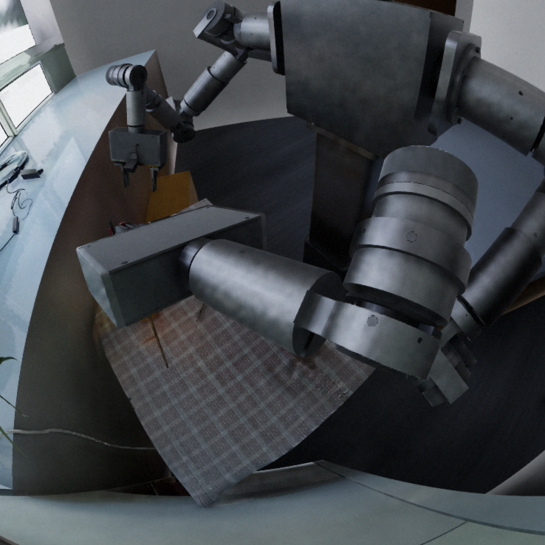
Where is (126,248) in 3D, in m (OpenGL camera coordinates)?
(-0.108, 0.017, -0.196)

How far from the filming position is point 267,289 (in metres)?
0.145

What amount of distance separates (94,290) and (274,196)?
1.896 metres

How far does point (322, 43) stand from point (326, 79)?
66mm

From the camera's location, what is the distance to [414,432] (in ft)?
3.677

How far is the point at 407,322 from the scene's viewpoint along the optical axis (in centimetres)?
11.2

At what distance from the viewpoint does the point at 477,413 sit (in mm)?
1122

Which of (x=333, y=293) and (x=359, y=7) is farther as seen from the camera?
(x=359, y=7)

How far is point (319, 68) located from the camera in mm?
407

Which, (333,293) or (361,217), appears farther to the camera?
(361,217)

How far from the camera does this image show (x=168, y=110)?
0.674 m

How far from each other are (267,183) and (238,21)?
5.295ft

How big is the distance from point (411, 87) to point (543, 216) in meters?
0.258

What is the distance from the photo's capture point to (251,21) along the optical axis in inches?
18.21

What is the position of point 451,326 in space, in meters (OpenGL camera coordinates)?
(0.249, -0.075, -0.346)

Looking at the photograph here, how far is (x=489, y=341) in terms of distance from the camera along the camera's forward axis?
1.331 m

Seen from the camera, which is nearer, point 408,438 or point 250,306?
point 250,306

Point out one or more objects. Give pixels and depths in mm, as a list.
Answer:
- silvery ring (20,155): 875 mm
